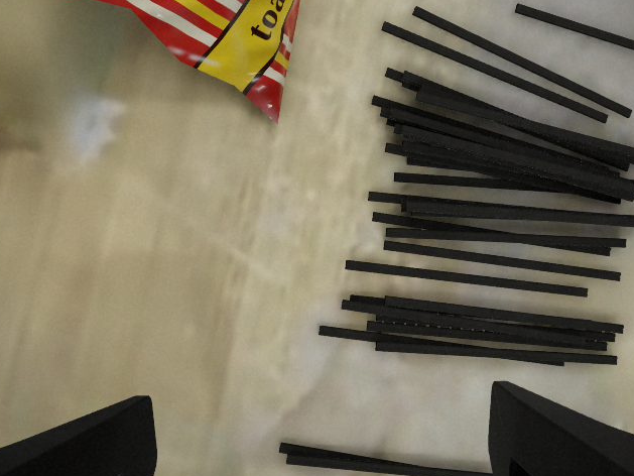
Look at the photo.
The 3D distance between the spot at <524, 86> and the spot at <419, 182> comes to 7.1 centimetres.
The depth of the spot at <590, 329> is 29.2 centimetres.
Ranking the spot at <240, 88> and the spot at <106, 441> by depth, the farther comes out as the spot at <240, 88>.
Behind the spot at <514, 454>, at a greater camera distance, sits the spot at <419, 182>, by 19.0 centimetres.
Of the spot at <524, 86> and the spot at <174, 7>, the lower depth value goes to the spot at <174, 7>.
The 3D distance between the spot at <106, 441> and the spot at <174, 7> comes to 17.0 centimetres.
